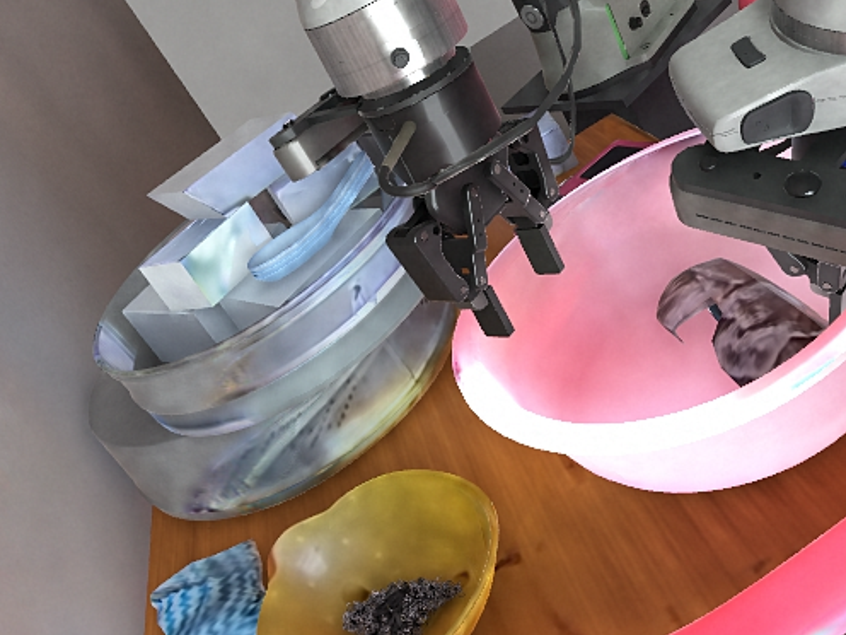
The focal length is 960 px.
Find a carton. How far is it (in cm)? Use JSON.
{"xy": [225, 258], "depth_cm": 83.4}
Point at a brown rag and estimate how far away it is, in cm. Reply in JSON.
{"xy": [759, 304], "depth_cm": 68.9}
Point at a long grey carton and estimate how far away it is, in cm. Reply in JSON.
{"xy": [231, 181], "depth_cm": 82.1}
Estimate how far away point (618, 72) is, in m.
1.207
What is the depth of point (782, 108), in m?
0.417
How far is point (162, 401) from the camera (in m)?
0.813
